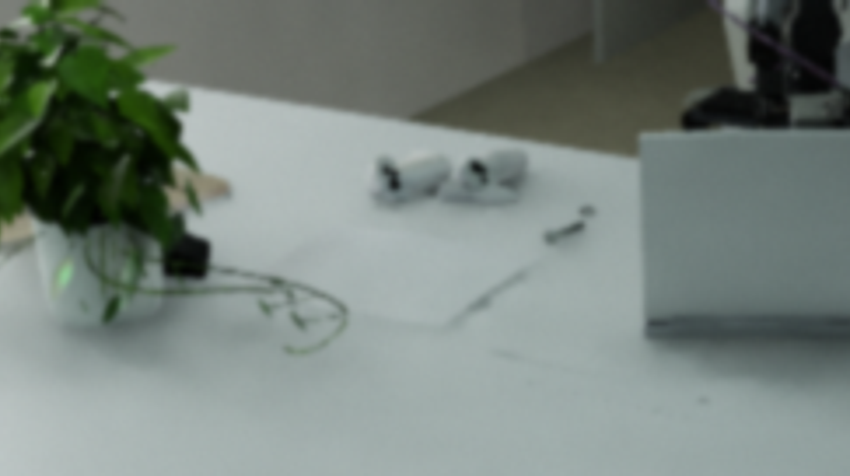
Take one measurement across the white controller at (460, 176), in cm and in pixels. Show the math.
True span ≈ 17.9 cm
Edge pixels: (371, 176), (510, 176)
Apparent span = 510 - 371 = 139 px
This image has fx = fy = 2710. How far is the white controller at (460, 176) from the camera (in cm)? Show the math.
Distance from the camera = focal length · true span / apparent span = 2710 · 17.9 / 139 = 349.0 cm
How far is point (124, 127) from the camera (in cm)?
304.1
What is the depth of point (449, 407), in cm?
286.1
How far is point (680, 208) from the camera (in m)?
2.844
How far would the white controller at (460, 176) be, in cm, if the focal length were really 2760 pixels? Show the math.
Distance from the camera = focal length · true span / apparent span = 2760 · 17.9 / 139 = 355.4 cm
